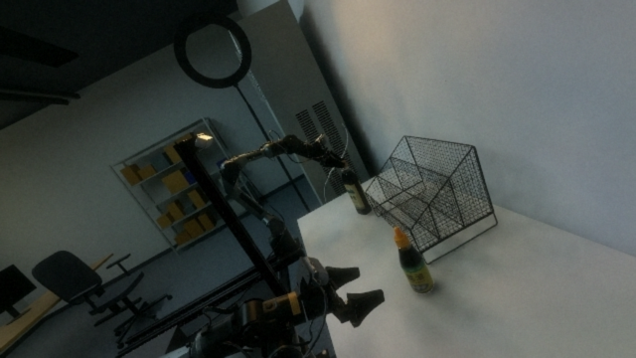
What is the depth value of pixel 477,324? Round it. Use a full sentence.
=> As far as I can tell, pixel 477,324 is 20 inches from the camera.
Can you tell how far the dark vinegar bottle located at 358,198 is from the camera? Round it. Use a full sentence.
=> Seen from the camera, the dark vinegar bottle located at 358,198 lies at a depth of 42 inches.
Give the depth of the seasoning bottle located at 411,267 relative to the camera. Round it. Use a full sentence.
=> The distance between the lens and the seasoning bottle located at 411,267 is 23 inches.
